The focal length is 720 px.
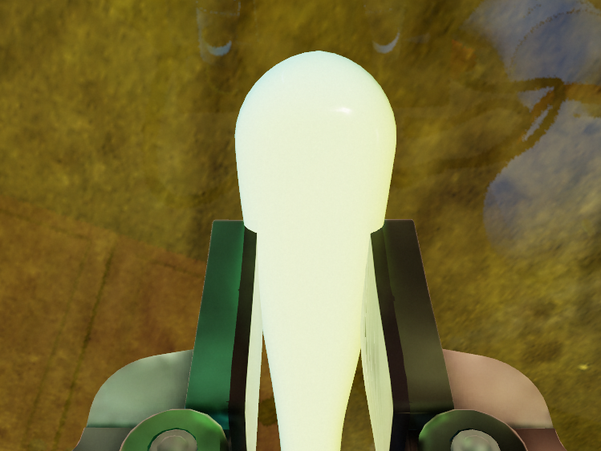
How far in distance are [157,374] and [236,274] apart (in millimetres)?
18

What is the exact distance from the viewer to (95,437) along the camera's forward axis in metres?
0.08

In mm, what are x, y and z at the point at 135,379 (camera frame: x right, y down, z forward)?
(-21, 19, 90)

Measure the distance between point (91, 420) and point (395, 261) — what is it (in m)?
0.05

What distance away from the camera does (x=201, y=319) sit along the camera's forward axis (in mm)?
93

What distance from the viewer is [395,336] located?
0.299ft

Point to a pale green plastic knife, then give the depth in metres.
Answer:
(299, 110), 0.094 metres

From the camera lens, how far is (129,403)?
8.7 centimetres

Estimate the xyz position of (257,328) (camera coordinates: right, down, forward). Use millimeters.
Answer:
(-6, 15, 107)

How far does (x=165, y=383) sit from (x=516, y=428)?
4.3 cm

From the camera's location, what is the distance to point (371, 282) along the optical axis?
0.10 metres

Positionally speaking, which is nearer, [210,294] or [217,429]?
[217,429]

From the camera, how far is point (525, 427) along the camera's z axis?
8.5cm

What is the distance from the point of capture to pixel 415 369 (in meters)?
0.09

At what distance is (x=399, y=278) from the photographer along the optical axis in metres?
0.10
